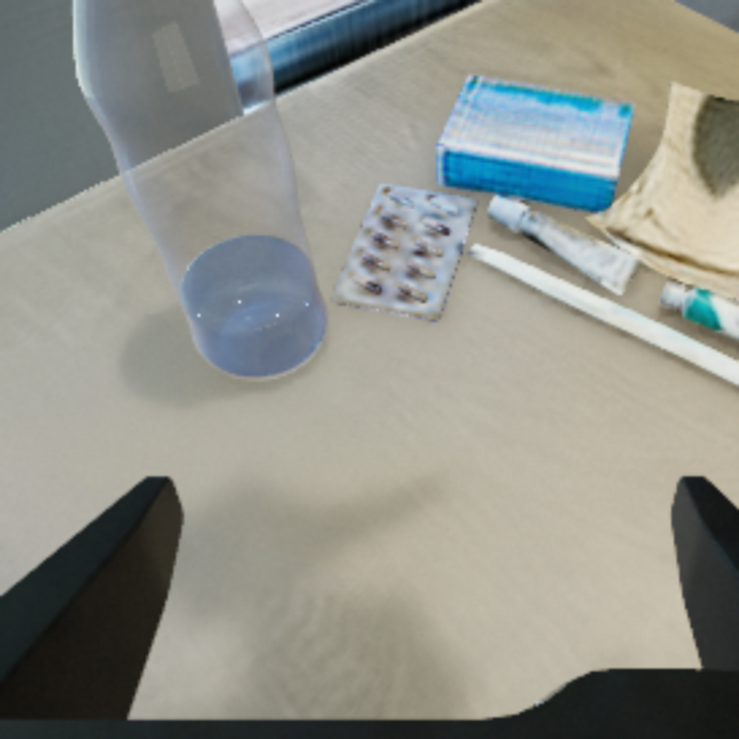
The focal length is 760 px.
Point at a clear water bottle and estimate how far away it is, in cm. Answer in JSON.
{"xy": [236, 296], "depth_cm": 32.0}
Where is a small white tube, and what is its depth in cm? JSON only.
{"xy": [621, 274], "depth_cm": 41.2}
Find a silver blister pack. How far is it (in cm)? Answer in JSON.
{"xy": [431, 231], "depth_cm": 43.2}
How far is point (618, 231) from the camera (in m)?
0.43
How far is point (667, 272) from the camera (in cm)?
41.4
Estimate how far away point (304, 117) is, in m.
0.49
